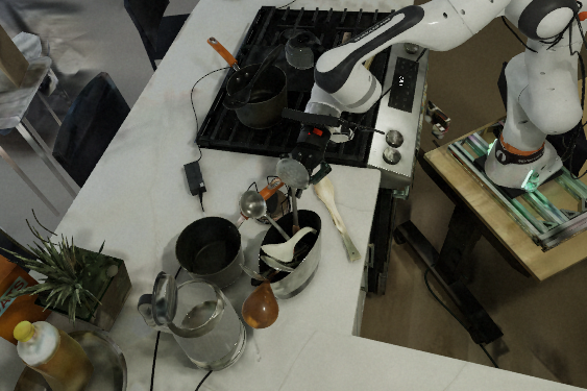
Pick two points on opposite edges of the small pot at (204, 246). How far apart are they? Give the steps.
Physical span ≈ 17.5 cm
Edges: (176, 244), (242, 251)
Span in pixels = sqrt((242 - 176)^2 + (251 - 244)^2) = 66 px
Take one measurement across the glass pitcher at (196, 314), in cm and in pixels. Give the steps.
Physical span ≈ 14.2 cm
Edges: (176, 340), (218, 288)
Span in pixels = sqrt((218 - 176)^2 + (340 - 288)^2) = 67 px
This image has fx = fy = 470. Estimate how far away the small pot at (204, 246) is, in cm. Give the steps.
Depth = focal length * physical span / span in pixels = 470 * 17.5 / 66 = 124.6 cm
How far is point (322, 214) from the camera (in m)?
1.32
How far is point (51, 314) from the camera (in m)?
1.27
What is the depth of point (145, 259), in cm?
133.3
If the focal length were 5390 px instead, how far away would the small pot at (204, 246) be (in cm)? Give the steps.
Depth = focal length * physical span / span in pixels = 5390 * 17.5 / 66 = 1429.2 cm
